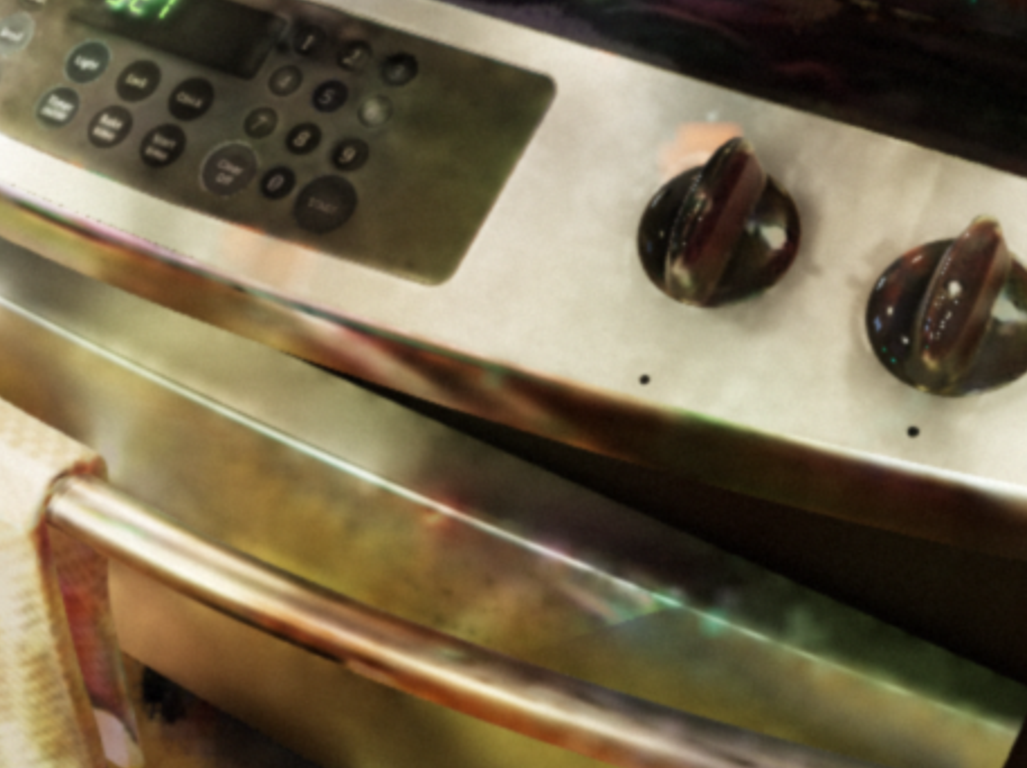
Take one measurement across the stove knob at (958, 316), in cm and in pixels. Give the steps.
True size ≈ 4.9 cm
Edges: (921, 245), (996, 390)
Apparent size = √((996 − 921)² + (390 − 245)²) = 163 px
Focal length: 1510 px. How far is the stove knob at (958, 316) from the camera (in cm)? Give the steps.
Depth = focal length × true size / apparent size = 1510 × 4.9 / 163 = 45.4 cm
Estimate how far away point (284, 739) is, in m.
0.797
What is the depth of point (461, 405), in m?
0.507
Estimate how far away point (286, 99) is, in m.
0.548
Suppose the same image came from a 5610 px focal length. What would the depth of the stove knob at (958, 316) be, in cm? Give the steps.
Depth = focal length × true size / apparent size = 5610 × 4.9 / 163 = 168.6 cm
